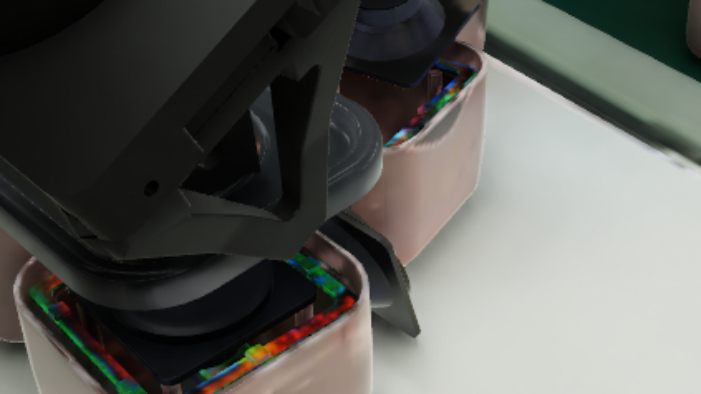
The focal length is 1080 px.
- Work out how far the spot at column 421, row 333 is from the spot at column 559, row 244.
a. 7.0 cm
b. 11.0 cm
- a.
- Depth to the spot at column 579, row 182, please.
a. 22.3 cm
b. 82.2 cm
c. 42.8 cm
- c.
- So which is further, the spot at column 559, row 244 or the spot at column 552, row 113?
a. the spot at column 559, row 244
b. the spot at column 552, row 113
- b.
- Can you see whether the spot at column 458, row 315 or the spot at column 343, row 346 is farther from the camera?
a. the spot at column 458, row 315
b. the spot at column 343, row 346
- a.
